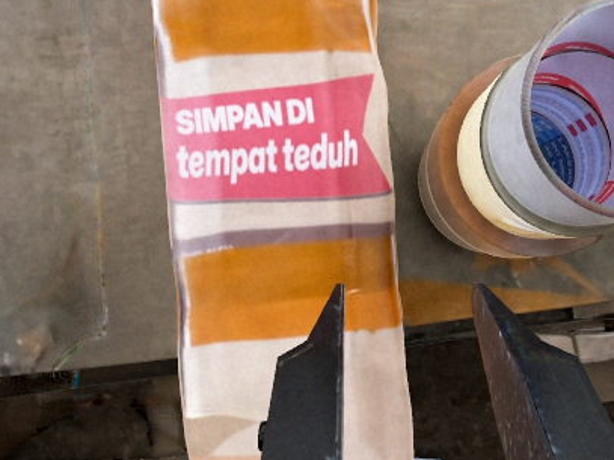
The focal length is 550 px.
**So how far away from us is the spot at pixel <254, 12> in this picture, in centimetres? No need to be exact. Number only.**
27

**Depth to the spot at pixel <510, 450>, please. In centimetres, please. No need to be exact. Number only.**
10

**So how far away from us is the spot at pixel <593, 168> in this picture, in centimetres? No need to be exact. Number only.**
29

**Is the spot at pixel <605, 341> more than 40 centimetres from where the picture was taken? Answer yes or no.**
yes

